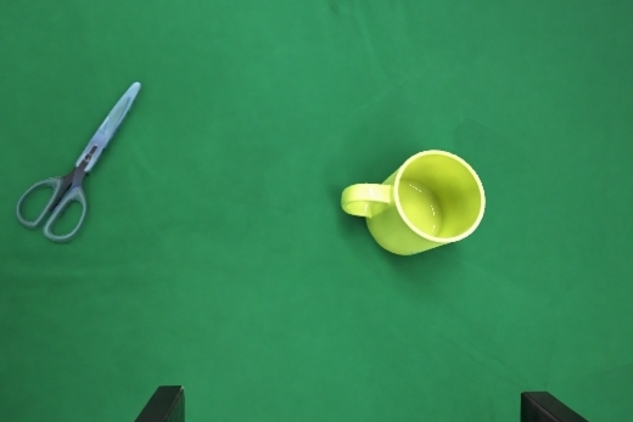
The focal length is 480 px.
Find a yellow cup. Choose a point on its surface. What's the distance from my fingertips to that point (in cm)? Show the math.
Where the fingertips would meet: at (346, 407), depth ≈ 13.7 cm
Yellow cup: at (446, 189), depth ≈ 49.7 cm
Ahead = object depth - fingertip depth = 49.7 - 13.7 = 36.0 cm
Right of the fingertips ≈ 14.6 cm
Down from the fingertips ≈ -6.7 cm
Total distance = √(ahead² + right² + down²) = √(36.0² + 14.6² + (-6.7)²) = 39.4 cm
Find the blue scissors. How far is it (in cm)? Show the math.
Position in the image: (74, 178)
Edge pixels: (54, 177), (83, 224)
Size in the image = √((83 - 54)² + (224 - 177)²) = 55 px
Real size ≈ 5.6 cm
Depth = focal length · real size / size in the image = 480 · 5.6 / 55 = 48.9 cm
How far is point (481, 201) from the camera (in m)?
0.438
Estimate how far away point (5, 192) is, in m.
0.472
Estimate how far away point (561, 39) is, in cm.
61.4
